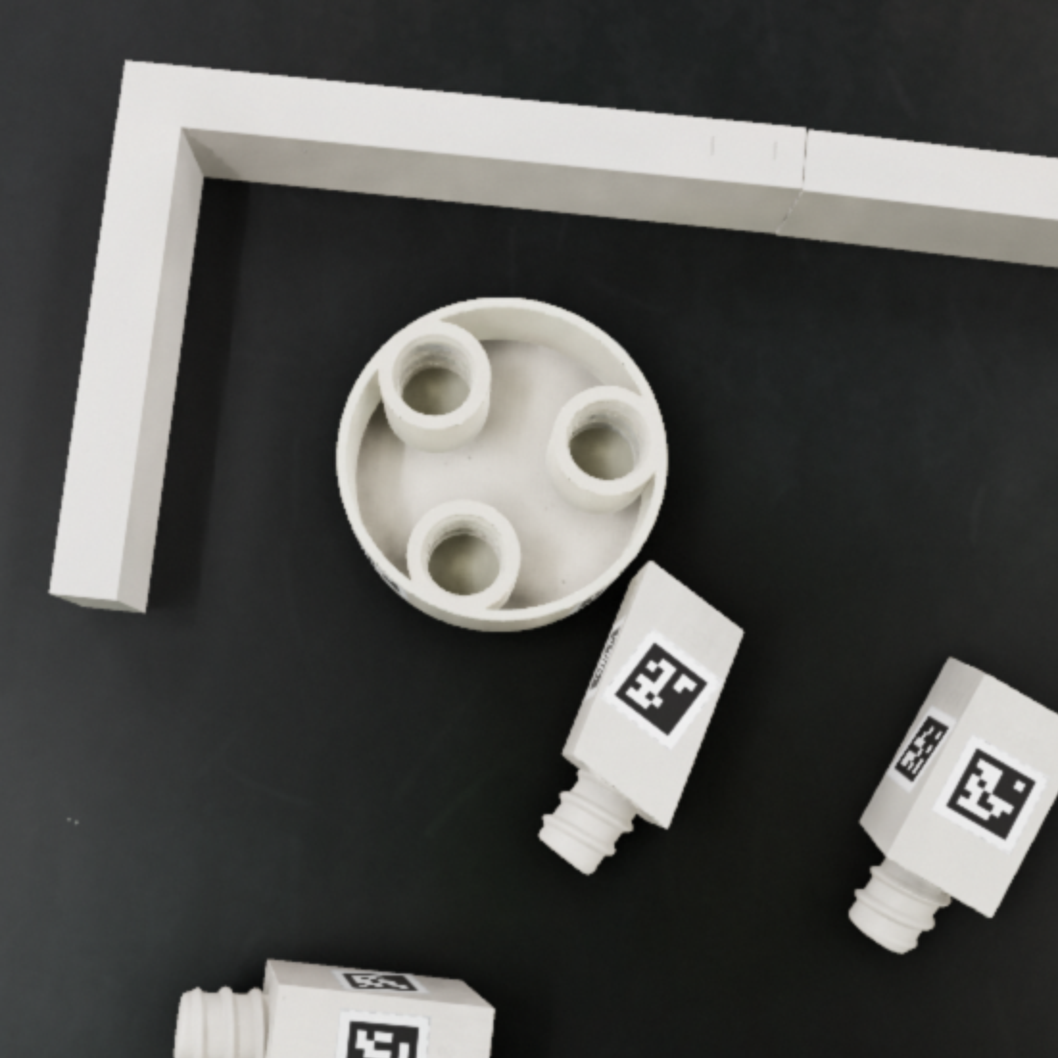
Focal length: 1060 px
In reality, the white shallow cylinder is 10.0 centimetres wide.
The camera sees the white shallow cylinder at a depth of 31.6 centimetres.
